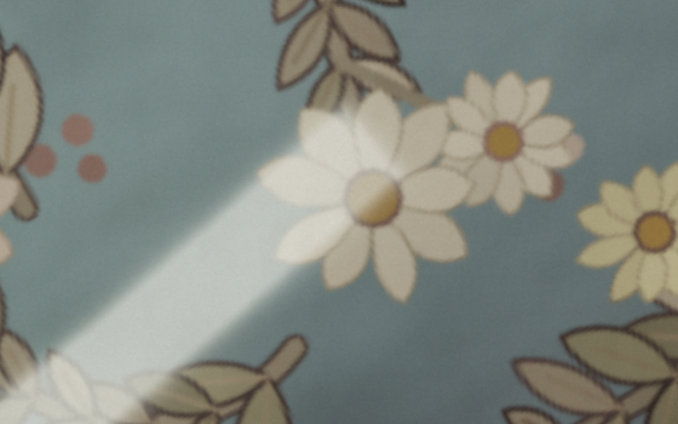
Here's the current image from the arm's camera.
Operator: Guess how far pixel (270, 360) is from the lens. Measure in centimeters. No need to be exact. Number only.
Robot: 16
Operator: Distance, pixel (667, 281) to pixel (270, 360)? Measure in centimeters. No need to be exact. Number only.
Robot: 4
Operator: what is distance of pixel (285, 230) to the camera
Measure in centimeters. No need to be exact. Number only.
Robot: 15
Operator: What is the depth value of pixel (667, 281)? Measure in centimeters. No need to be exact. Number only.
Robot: 15
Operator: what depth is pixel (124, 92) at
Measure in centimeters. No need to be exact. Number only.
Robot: 15
